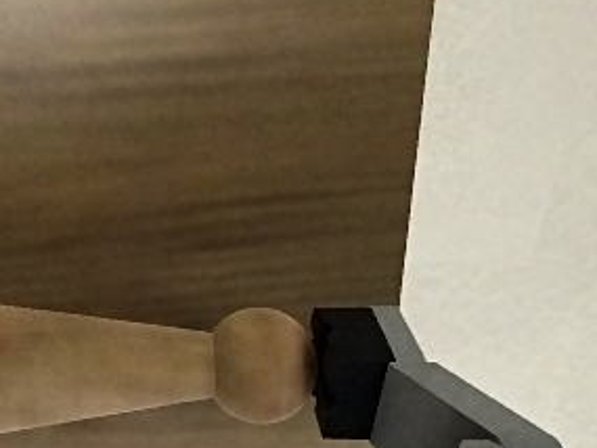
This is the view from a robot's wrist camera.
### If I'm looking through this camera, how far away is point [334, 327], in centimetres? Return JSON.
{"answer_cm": 10.9}

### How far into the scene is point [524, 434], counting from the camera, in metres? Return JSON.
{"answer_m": 0.091}

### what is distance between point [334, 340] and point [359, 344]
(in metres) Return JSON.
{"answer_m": 0.004}

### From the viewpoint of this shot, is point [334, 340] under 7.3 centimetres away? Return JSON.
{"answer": false}

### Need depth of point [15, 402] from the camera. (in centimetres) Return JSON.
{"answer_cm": 9.3}

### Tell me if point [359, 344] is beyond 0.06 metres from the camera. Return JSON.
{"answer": true}

